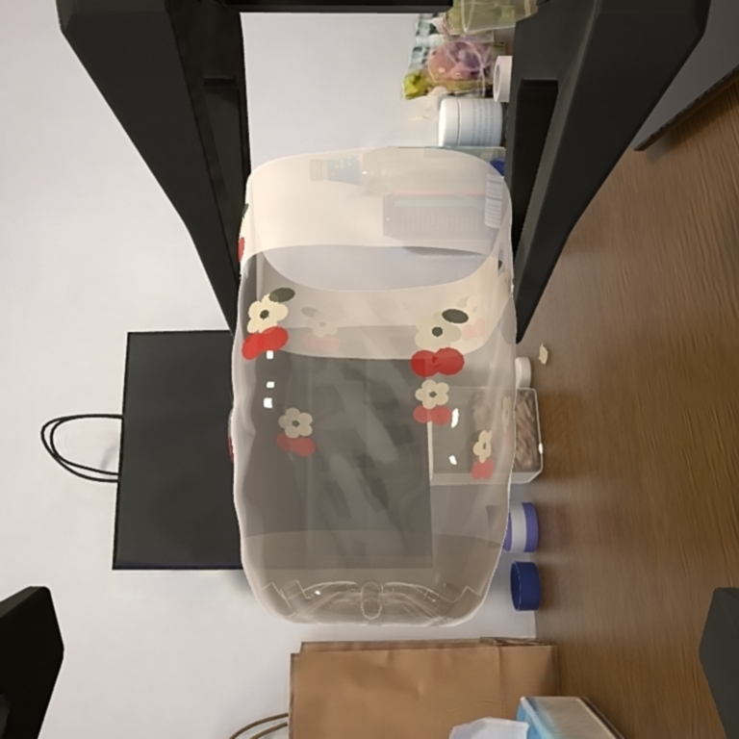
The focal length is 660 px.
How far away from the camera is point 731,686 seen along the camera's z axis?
94 mm

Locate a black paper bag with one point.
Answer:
[162, 416]

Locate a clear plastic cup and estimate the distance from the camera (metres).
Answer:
(400, 264), 0.135 metres

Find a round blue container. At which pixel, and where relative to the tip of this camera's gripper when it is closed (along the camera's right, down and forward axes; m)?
[529, 590], offset (0.171, 0.200, 0.610)

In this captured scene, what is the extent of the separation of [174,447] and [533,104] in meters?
0.598

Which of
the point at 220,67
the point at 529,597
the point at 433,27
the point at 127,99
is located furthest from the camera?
the point at 433,27

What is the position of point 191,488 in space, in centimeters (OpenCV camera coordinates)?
(-18.4, 12.2, 67.8)

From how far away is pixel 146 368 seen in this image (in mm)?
703

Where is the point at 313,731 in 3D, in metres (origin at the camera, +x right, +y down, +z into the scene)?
(-0.057, 0.364, 0.662)

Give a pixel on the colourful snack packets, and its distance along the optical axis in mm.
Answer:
(445, 61), 892 mm

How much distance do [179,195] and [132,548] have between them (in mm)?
614

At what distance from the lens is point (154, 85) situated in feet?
0.380

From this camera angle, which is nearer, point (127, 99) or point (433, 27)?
point (127, 99)

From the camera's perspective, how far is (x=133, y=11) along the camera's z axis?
107 millimetres

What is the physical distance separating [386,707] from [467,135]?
2.342 ft

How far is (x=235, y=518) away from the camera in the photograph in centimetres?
67.0

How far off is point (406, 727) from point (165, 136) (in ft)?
2.189

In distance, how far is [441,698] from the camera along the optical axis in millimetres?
655

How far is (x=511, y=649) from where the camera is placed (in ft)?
2.162

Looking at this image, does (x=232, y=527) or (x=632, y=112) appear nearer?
(x=632, y=112)

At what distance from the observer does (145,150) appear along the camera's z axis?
0.409ft
